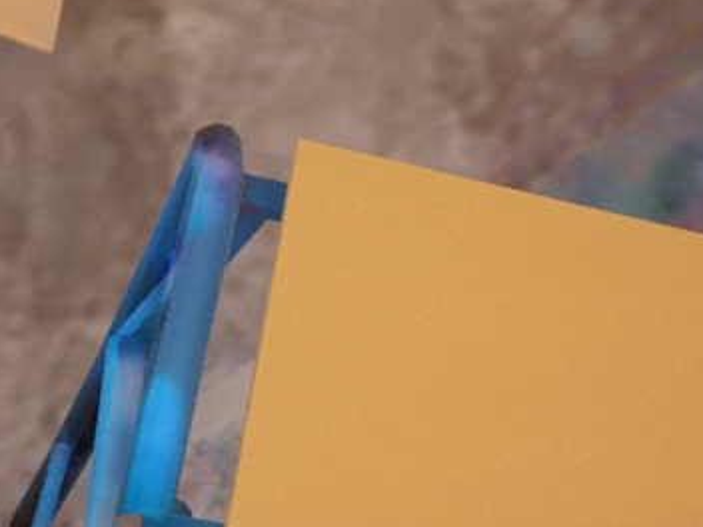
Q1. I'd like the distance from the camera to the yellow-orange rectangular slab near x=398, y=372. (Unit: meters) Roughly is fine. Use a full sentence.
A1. The range from the camera to the yellow-orange rectangular slab near x=398, y=372 is 0.98 m.

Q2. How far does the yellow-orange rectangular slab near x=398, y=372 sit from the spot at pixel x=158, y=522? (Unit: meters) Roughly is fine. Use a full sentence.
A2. The 3D distance between the spot at pixel x=158, y=522 and the yellow-orange rectangular slab near x=398, y=372 comes to 0.12 m.

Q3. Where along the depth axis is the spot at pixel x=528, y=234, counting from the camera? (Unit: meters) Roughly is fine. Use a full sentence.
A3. The spot at pixel x=528, y=234 is at a depth of 1.03 m.

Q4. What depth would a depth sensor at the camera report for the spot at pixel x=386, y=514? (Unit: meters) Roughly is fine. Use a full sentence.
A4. In this image, the depth of the spot at pixel x=386, y=514 is roughly 0.94 m.

